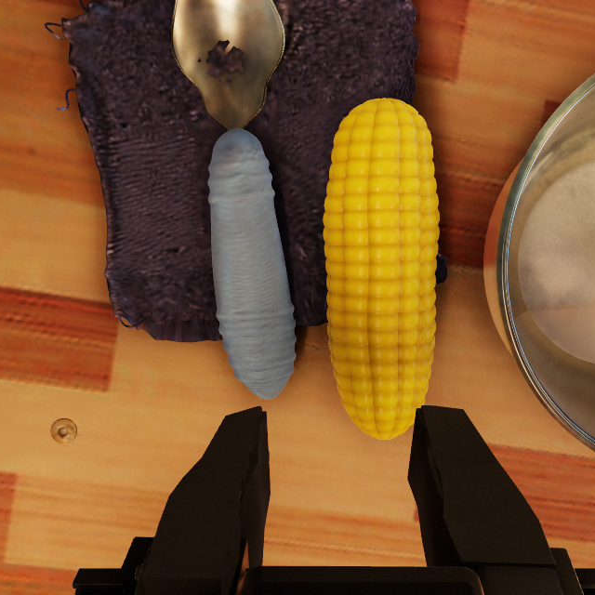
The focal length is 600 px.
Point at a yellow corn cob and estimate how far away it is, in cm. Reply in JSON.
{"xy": [386, 248], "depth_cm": 15.8}
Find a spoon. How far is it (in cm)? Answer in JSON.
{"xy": [256, 250], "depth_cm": 17.4}
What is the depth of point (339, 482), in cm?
20.3
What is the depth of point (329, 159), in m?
0.19
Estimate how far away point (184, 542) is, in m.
0.10
